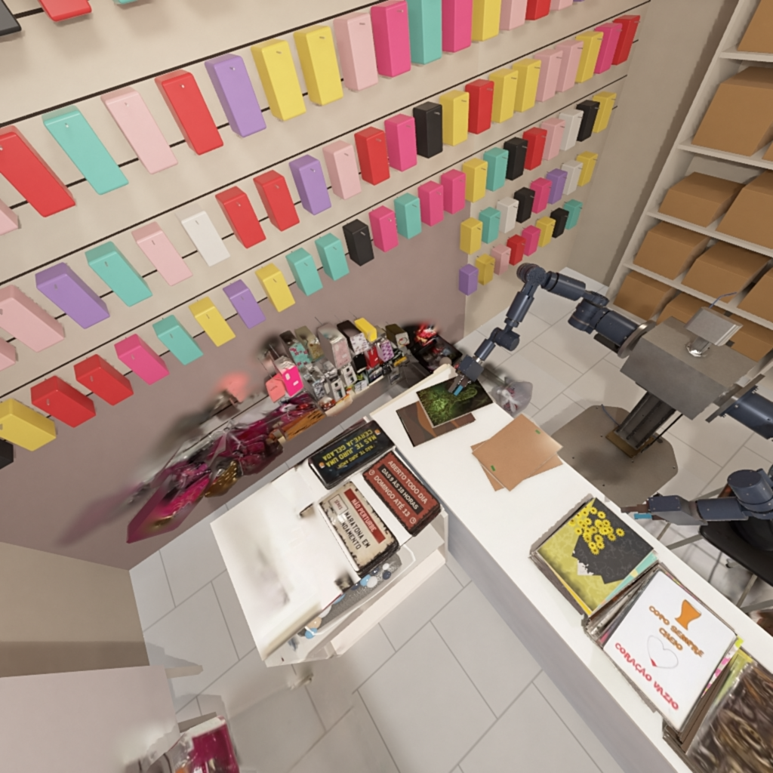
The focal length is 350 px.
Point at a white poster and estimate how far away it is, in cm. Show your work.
Pixel: (674, 656)
Edges: (638, 688), (706, 609)
Size in the image = sqrt((706 - 638)^2 + (688 - 609)^2) = 104 px
Physical size ≈ 28.8 cm
Depth = focal length * physical size / size in the image = 350 * 28.8 / 104 = 96.9 cm
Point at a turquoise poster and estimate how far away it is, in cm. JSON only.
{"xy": [630, 578], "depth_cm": 105.8}
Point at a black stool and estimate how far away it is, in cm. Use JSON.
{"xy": [760, 568], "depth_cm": 132.6}
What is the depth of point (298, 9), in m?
1.17
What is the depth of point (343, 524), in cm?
131.5
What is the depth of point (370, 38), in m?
1.23
